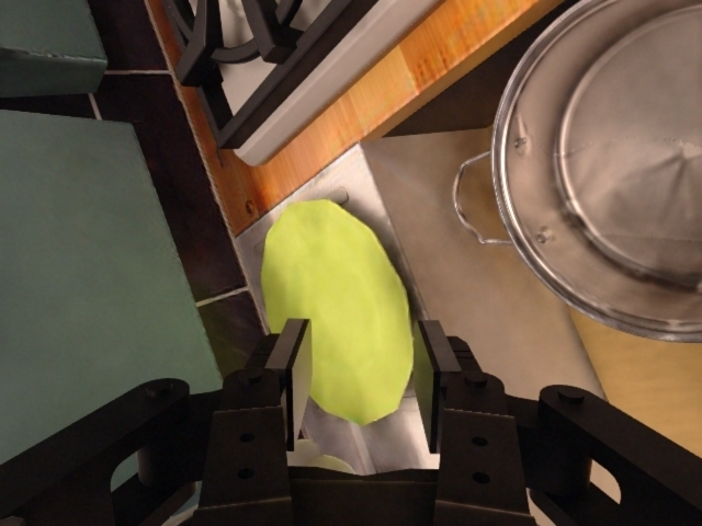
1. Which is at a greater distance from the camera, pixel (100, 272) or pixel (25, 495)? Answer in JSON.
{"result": "pixel (100, 272)"}
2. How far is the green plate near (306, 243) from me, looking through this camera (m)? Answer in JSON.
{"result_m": 0.223}
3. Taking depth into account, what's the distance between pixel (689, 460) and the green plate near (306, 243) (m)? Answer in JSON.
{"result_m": 0.164}
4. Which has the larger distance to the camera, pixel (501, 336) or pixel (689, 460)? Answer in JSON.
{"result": "pixel (501, 336)"}
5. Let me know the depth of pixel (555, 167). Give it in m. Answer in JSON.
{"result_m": 0.184}
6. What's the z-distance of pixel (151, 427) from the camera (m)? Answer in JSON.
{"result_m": 0.096}
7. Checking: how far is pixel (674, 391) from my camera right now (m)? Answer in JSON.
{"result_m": 0.224}
